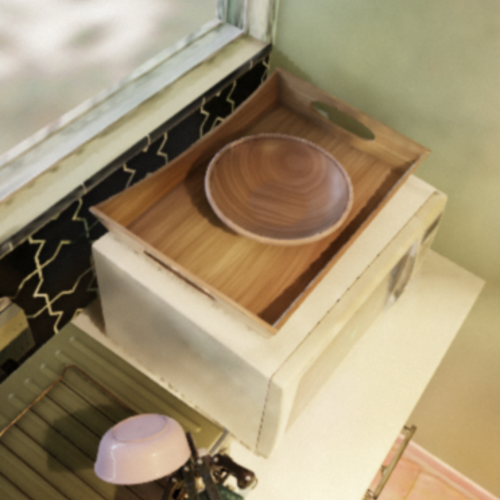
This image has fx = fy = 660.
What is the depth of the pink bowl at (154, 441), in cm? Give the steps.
Physical size ≈ 10.9 cm
Opposite edges: (94, 464), (184, 434)
Size in pixels = sqrt((184 - 94)^2 + (464 - 434)^2) = 95 px
Distance = focal length * physical size / size in pixels = 660 * 10.9 / 95 = 75.7 cm
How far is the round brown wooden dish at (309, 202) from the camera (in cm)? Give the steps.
Physical size ≈ 25.2 cm
Opposite edges: (204, 189), (352, 189)
Size in pixels = 352 - 204 = 148 px
Distance = focal length * physical size / size in pixels = 660 * 25.2 / 148 = 112.4 cm
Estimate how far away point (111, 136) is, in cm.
118.3
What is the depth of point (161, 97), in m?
1.27
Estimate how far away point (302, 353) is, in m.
0.99
